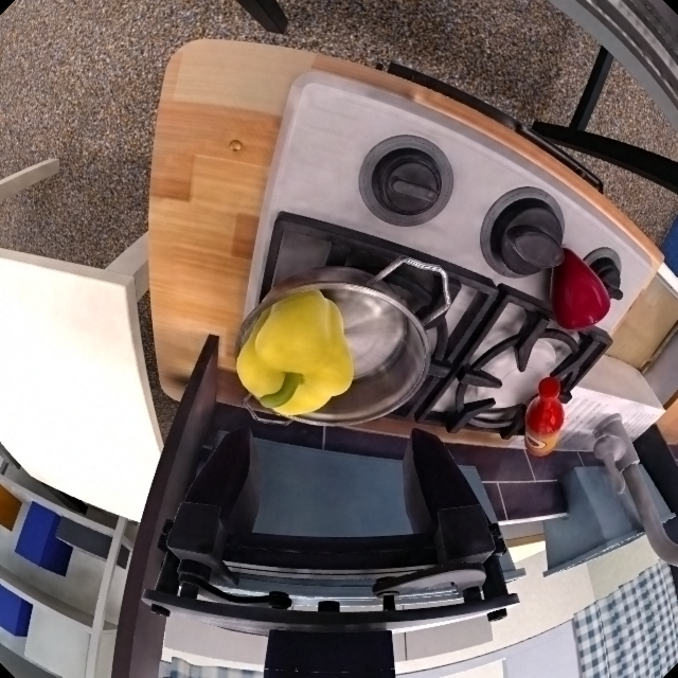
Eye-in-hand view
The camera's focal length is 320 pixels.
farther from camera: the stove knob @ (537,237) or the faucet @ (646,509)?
the faucet
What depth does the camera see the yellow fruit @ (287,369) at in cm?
12.8 cm
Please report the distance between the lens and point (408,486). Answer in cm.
10.1 cm
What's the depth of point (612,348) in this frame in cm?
37.2 cm
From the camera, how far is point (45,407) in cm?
37.2 cm
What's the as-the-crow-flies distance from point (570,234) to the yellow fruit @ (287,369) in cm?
18.6 cm
